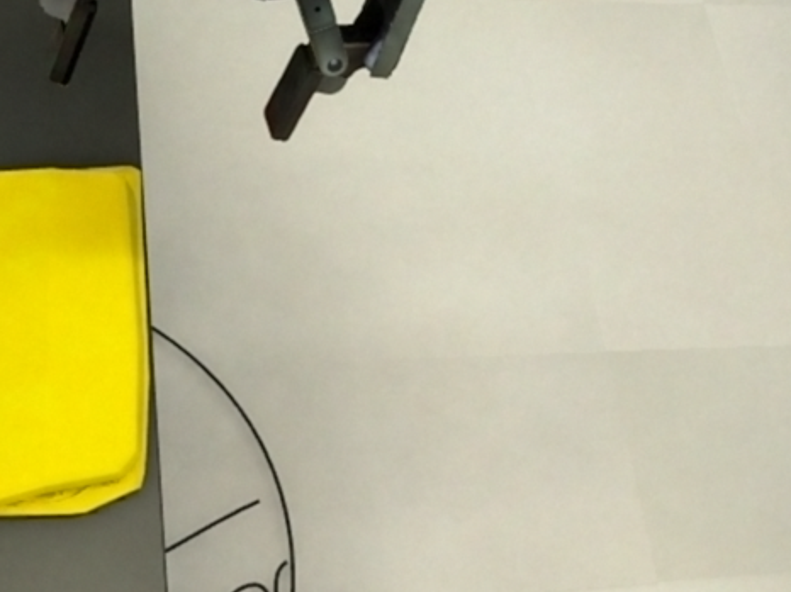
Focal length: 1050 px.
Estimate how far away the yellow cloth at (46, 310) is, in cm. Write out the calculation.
True span ≈ 17.6 cm
Edge pixels: (46, 169), (46, 513)
Span in the image = 513 − 169 = 344 px
Distance from the camera = focal length × true span / span in the image = 1050 × 17.6 / 344 = 53.7 cm
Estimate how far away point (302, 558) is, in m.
1.205
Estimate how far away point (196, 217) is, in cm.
138.3
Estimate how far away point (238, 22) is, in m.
1.539
